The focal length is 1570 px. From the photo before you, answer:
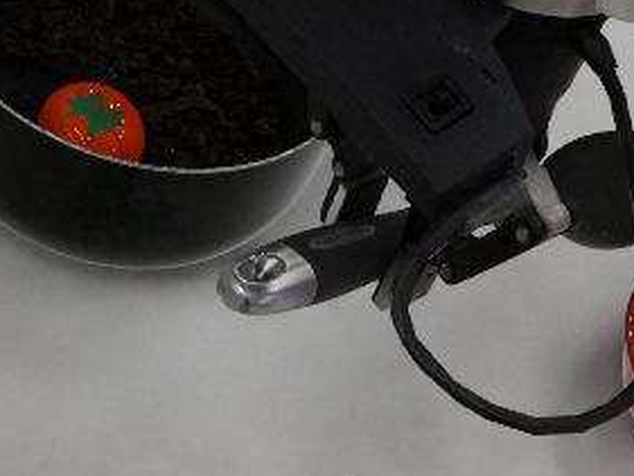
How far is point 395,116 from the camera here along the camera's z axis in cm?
44.5

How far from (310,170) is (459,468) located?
0.596ft

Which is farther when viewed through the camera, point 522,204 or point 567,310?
point 567,310

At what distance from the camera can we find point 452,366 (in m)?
0.894

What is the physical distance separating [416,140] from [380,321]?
0.462 metres

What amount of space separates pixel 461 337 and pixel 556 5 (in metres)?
0.444

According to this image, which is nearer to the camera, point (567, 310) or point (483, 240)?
point (483, 240)

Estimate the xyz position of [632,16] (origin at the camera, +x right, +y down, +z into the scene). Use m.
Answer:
(0.098, -0.068, 0.492)

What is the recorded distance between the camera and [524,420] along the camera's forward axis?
416 mm

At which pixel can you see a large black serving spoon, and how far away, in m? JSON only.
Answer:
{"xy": [271, 269], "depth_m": 0.585}

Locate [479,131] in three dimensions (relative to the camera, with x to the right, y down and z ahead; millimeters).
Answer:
(46, -30, 444)

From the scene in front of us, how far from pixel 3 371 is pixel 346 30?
15.89 inches

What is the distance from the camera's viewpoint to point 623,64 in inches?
42.98

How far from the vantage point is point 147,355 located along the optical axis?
83.6cm

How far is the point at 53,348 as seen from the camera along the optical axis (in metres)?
0.821

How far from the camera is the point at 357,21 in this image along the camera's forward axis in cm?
46.3

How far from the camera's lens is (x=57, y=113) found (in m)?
0.856
